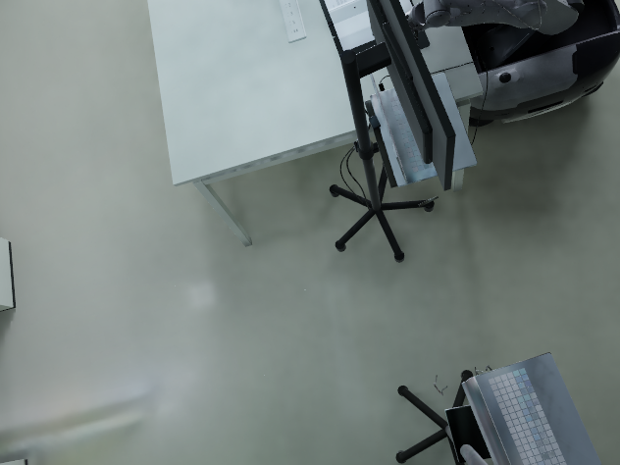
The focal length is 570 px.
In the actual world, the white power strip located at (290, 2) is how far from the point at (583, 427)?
About 1.84 m
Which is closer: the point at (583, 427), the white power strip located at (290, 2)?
The point at (583, 427)
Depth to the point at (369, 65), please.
About 1.53 m
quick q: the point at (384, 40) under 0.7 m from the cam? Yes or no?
No
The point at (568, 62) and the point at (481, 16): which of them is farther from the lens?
The point at (568, 62)
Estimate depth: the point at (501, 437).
About 1.69 m
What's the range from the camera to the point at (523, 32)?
About 2.56 m
